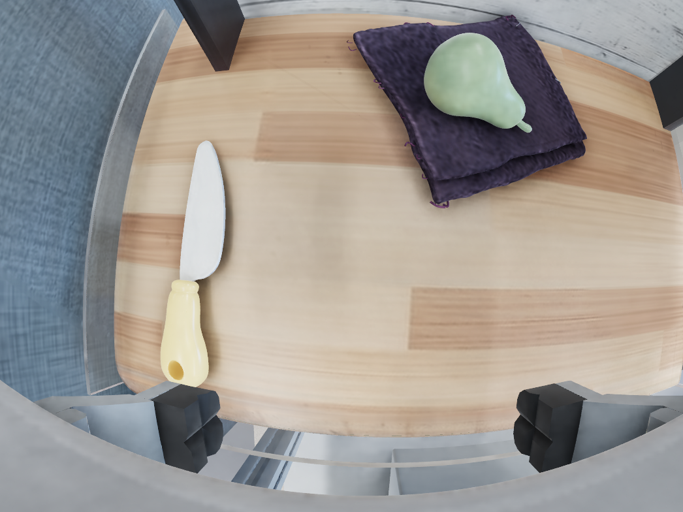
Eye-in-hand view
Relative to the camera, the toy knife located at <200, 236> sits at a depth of 15.0 cm.
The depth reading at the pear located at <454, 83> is 10.7 cm.
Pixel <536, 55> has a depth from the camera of 13.5 cm.
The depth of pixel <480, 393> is 14.1 cm.
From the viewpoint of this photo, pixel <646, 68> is 13.0 cm away.
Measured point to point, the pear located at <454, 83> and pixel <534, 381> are 15.1 cm apart.
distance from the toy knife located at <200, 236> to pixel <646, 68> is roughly 33.1 cm
